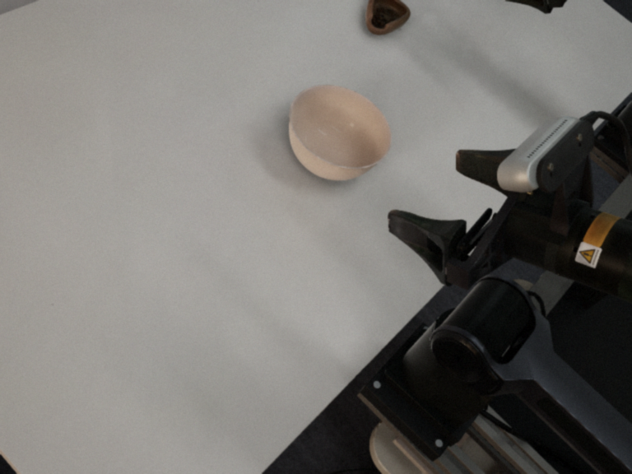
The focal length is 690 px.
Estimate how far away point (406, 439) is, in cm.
76.4
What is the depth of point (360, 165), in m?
0.985
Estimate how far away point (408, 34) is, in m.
1.202
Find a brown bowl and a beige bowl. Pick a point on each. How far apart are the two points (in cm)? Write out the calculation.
Brown bowl: pixel (393, 6), depth ≈ 121.1 cm
Beige bowl: pixel (335, 142), depth ≈ 101.0 cm
Difference across the image ≈ 28.9 cm
Depth difference = 121.1 − 101.0 = 20.1 cm
Total distance = √(difference across the image² + depth difference²) = √(28.9² + 20.1²) = 35.2 cm
